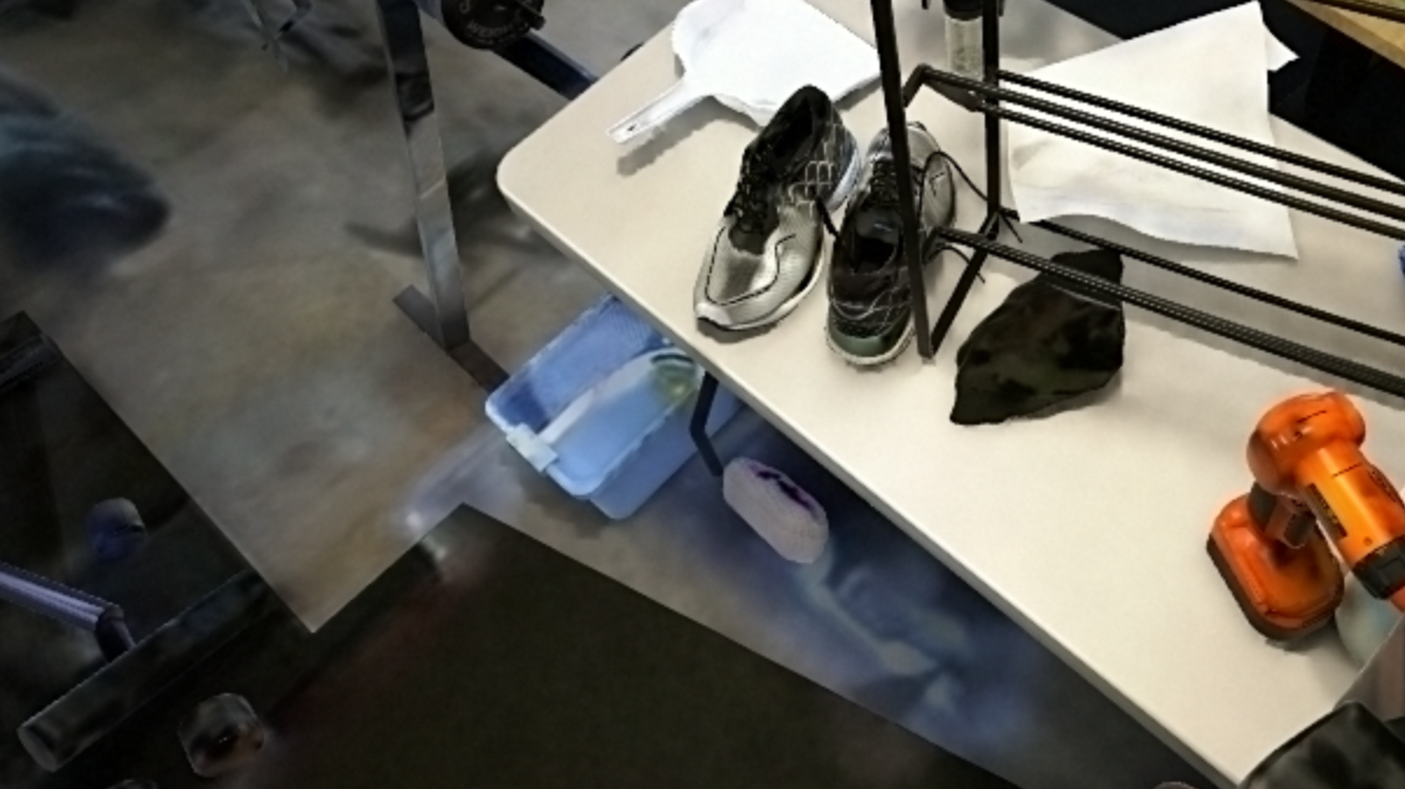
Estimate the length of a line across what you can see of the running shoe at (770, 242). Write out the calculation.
Actual size ~ 26.6 cm
Edges: (735, 331), (828, 96)
Size in the image = sqrt((828 - 735)**2 + (331 - 96)**2) = 253 px
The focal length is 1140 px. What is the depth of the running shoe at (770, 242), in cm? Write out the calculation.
Distance = focal length * actual size / size in the image = 1140 * 26.6 / 253 = 119.9 cm
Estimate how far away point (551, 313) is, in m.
2.274
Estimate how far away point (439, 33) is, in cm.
277.7
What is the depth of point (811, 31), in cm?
138.2
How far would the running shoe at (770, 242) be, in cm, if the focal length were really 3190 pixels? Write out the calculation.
Distance = focal length * actual size / size in the image = 3190 * 26.6 / 253 = 335.4 cm
